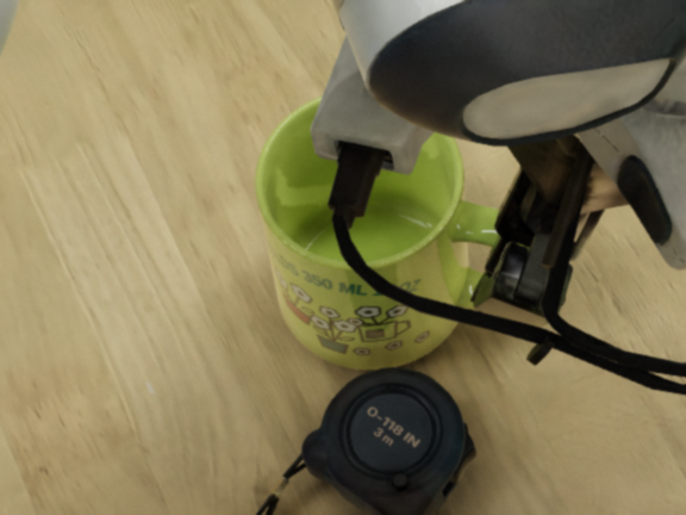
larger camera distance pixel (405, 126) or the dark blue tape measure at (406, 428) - The dark blue tape measure at (406, 428).
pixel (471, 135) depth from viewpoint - 96 centimeters.
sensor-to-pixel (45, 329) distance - 131 centimeters.
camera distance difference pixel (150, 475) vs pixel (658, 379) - 21 centimeters.
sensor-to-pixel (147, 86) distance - 136 centimeters.
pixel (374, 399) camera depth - 124 centimeters.
